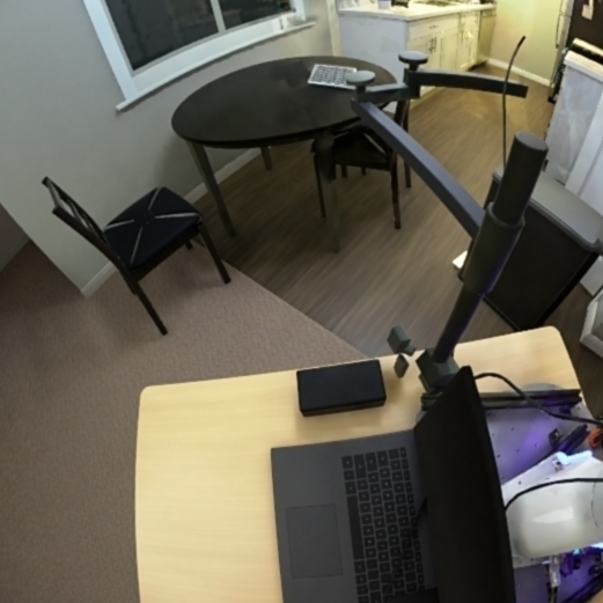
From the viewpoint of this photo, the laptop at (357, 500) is 45.4 centimeters away.
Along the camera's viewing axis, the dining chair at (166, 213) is 136.4 centimeters out.
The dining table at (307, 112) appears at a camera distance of 116.0 centimeters.
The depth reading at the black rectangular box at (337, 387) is 53.8 centimeters.
